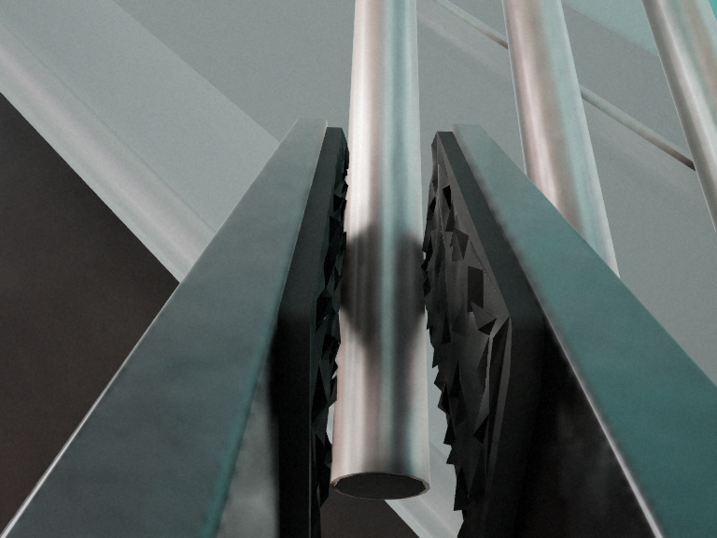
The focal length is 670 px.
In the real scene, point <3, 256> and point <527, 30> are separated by 8.7 in, point to point.
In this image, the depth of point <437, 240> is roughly 3.0 in.
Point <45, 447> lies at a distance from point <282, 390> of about 8.3 in.
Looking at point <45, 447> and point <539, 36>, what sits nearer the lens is point <539, 36>.
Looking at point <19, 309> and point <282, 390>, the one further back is point <19, 309>.
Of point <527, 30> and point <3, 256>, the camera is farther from point <3, 256>.
